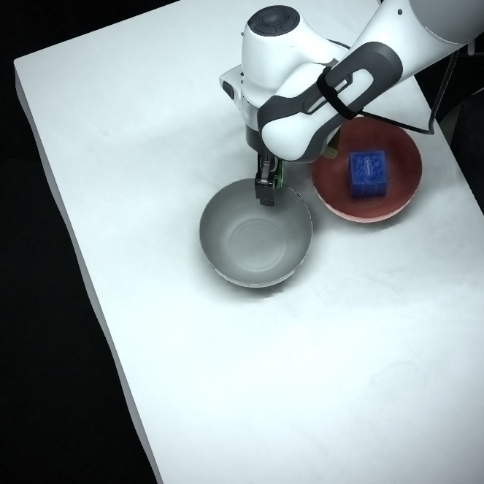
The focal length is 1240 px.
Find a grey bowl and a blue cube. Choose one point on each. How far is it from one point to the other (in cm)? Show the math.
Grey bowl: pixel (278, 244), depth ~ 192.2 cm
Blue cube: pixel (366, 174), depth ~ 190.2 cm
Difference in the image plane ~ 17.3 cm
Depth difference = 192.2 - 190.2 = 2.0 cm
Distance = sqrt(difference in the image plane**2 + depth difference**2) = sqrt(17.3**2 + 2.0**2) = 17.4 cm
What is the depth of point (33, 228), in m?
2.757
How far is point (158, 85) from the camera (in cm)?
204.1
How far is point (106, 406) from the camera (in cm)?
259.7
